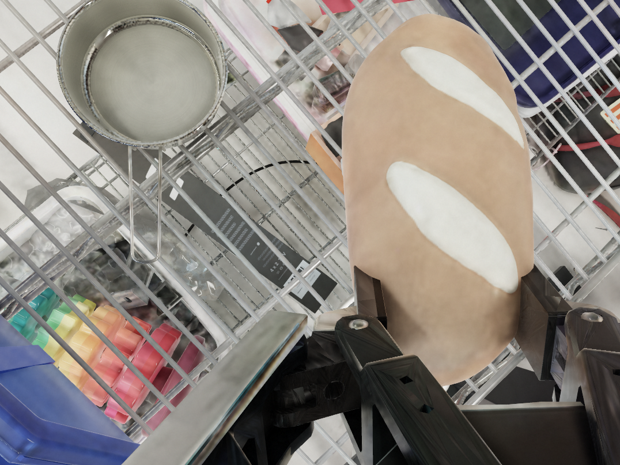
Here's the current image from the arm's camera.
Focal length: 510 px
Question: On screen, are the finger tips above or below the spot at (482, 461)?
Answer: above

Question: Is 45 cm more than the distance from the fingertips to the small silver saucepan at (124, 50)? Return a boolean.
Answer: true

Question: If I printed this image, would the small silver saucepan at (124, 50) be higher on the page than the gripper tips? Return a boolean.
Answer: true

